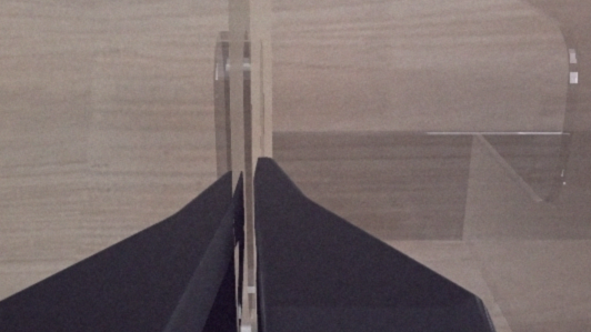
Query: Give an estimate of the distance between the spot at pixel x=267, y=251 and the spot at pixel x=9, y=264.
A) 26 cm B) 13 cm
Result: A
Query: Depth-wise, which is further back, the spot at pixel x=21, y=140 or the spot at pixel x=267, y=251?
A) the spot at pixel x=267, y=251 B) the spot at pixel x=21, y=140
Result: B
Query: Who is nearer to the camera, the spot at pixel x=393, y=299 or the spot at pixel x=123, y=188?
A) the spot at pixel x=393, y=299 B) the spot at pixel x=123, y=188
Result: A
